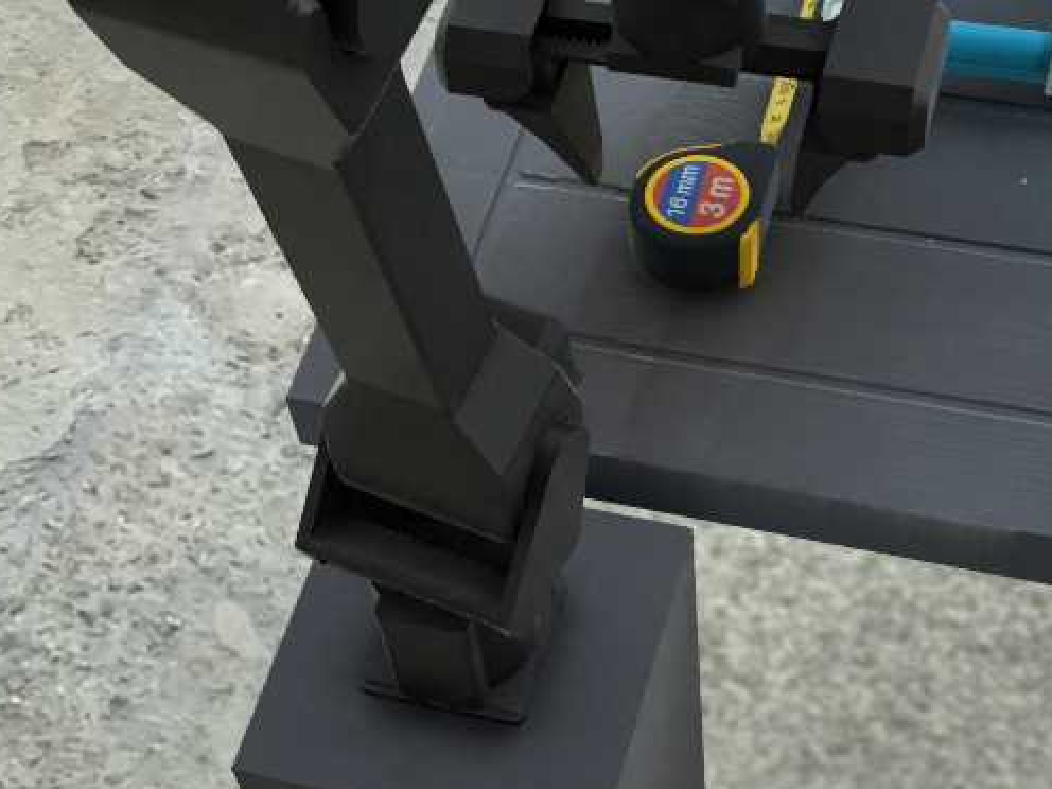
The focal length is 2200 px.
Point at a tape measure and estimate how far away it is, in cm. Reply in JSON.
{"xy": [703, 206], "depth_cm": 88.7}
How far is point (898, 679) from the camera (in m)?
1.608
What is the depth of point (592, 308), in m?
0.907
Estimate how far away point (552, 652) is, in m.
0.822
